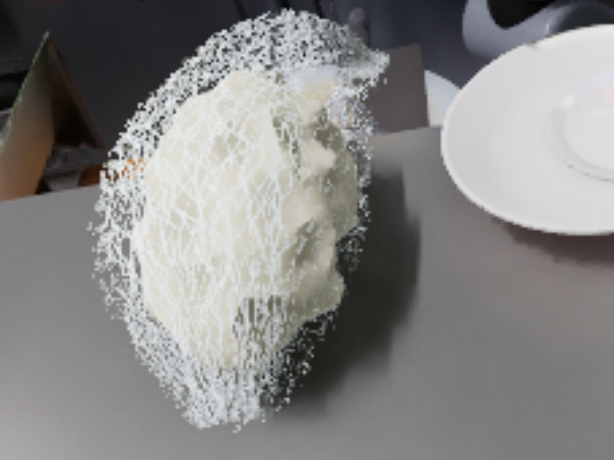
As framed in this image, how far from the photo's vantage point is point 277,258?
0.475 meters

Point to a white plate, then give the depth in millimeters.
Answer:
(555, 123), 619 millimeters

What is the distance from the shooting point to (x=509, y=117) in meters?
0.625

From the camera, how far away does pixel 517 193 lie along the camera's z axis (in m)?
0.574

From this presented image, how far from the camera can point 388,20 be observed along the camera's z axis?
223.1cm

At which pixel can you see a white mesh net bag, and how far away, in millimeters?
(212, 271), 472 millimeters

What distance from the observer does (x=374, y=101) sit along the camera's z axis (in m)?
1.277

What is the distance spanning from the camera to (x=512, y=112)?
628 millimetres

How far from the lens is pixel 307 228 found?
0.486 meters
